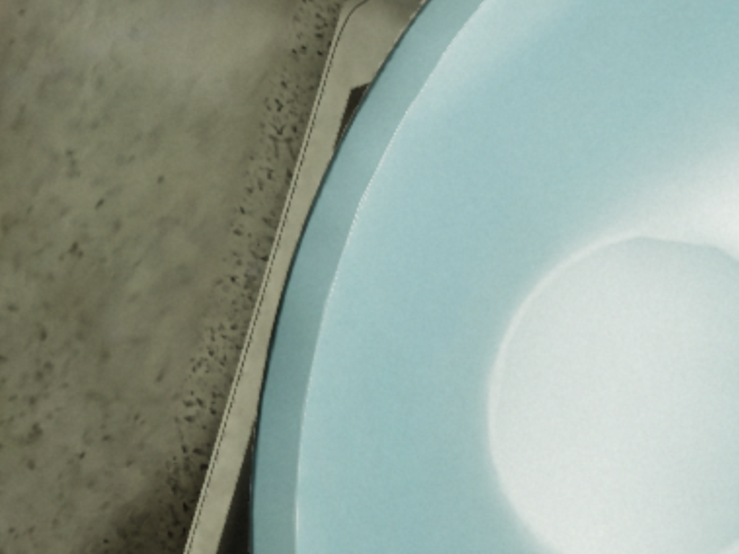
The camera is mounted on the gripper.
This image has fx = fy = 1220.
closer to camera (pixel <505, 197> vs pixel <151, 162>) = Pixel <505, 197>.
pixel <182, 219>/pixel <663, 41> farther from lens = Pixel <182, 219>.
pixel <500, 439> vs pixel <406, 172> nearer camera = Pixel <406, 172>.
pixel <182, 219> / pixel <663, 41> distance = 32.8 centimetres.
